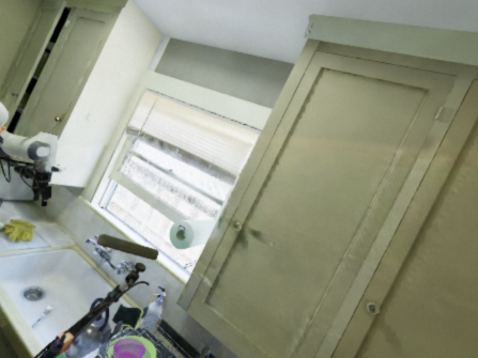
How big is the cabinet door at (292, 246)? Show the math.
True size ≈ 108.1 cm
Edges: (237, 356), (386, 64)
Apparent size = sqrt((386 - 237)^2 + (356 - 64)^2) = 328 px
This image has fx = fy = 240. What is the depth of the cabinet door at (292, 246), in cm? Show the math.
Depth = focal length * true size / apparent size = 240 * 108.1 / 328 = 79.1 cm
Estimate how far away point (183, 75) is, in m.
1.533
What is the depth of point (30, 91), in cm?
195.3
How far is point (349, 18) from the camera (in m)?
0.818
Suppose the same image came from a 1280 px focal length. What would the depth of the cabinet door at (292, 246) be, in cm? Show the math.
Depth = focal length * true size / apparent size = 1280 * 108.1 / 328 = 421.9 cm
